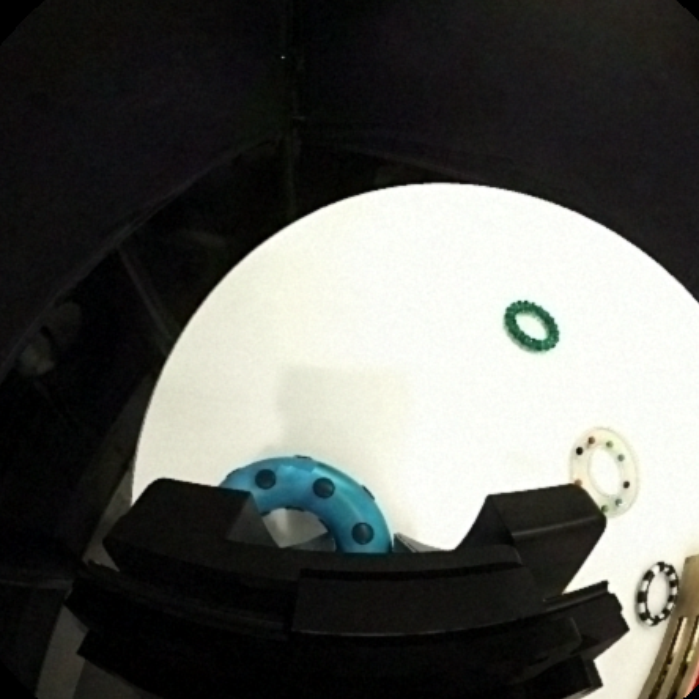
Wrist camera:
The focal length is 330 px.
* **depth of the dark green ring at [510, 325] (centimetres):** 29.1
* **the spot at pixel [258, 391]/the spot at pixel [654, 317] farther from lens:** spot at pixel [654, 317]
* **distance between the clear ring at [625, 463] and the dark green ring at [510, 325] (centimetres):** 17.3
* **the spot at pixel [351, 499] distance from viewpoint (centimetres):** 13.5
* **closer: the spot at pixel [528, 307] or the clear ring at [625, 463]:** clear ring at [625, 463]
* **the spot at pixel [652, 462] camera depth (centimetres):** 20.8
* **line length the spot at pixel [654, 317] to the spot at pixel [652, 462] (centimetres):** 25.3
